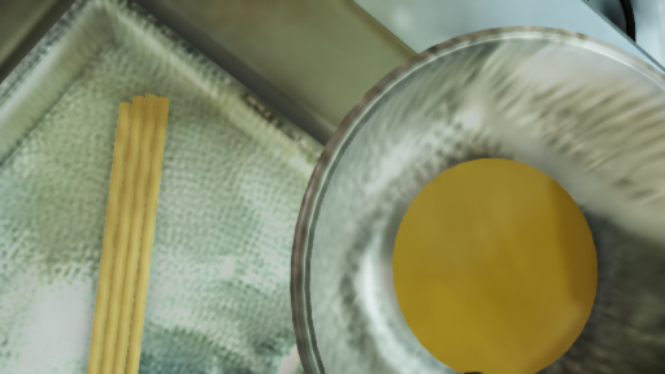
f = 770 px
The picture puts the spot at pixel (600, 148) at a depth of 20.5 cm.
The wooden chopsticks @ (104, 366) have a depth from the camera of 38.0 cm.
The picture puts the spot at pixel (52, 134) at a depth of 40.2 cm.
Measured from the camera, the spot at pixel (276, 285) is 40.6 cm away.
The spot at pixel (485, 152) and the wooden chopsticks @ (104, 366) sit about 24.7 cm from each other.
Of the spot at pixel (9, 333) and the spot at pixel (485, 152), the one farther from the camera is the spot at pixel (9, 333).
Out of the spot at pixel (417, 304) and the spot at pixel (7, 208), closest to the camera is the spot at pixel (417, 304).
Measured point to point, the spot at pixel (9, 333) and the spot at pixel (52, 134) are 10.3 cm apart.
